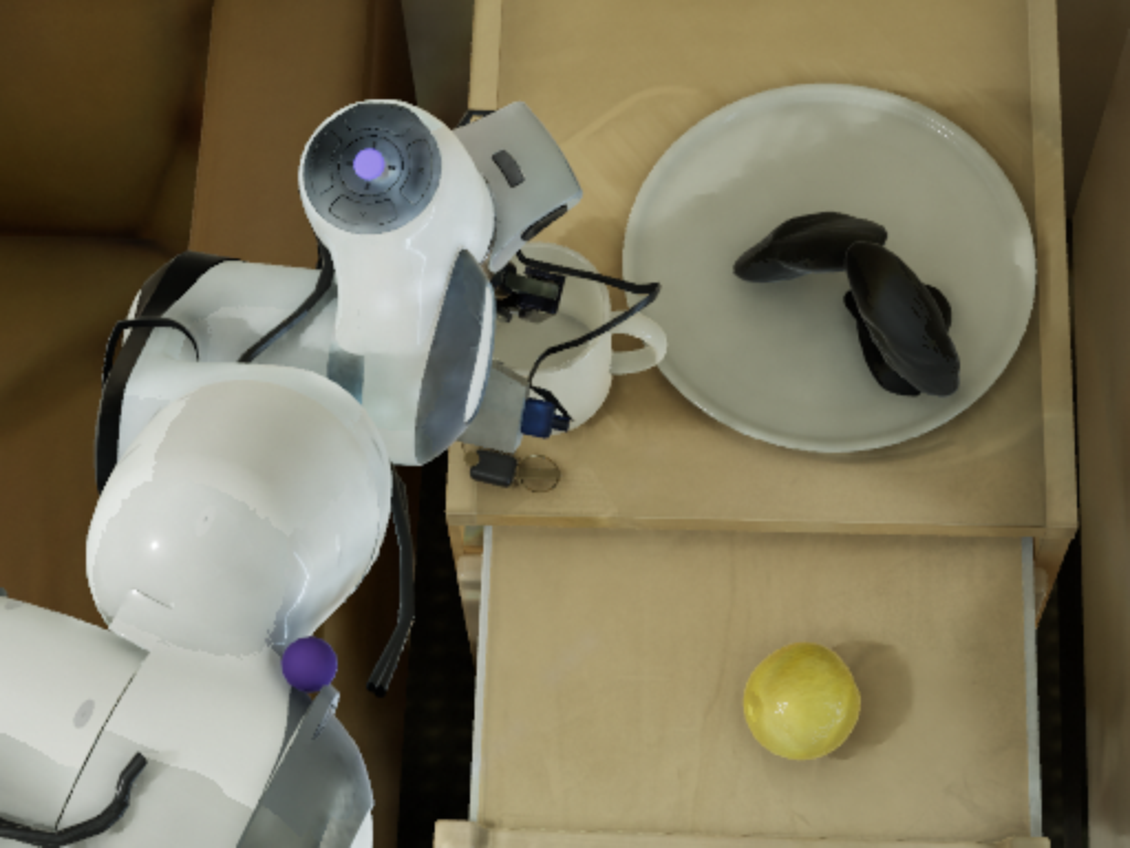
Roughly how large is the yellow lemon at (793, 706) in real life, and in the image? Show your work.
Real span ≈ 7.1 cm
Edges: (752, 734), (849, 670)
Span in pixels = √((849 - 752)² + (734 - 670)²) = 116 px
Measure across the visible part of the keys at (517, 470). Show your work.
Real span ≈ 6.0 cm
Edges: (465, 462), (560, 477)
Span in pixels = √((560 - 465)² + (477 - 462)²) = 96 px
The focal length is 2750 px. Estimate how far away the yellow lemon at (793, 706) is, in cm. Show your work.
Depth = focal length · real span / span in pixels = 2750 · 7.1 / 116 = 168.3 cm
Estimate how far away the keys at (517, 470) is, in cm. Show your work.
Depth = focal length · real span / span in pixels = 2750 · 6.0 / 96 = 171.9 cm
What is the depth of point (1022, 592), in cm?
174.4
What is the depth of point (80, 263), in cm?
206.4
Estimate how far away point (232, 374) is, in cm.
116.8
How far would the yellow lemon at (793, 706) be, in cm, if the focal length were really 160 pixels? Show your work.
Depth = focal length · real span / span in pixels = 160 · 7.1 / 116 = 9.8 cm
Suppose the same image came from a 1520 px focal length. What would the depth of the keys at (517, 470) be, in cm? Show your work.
Depth = focal length · real span / span in pixels = 1520 · 6.0 / 96 = 95.0 cm
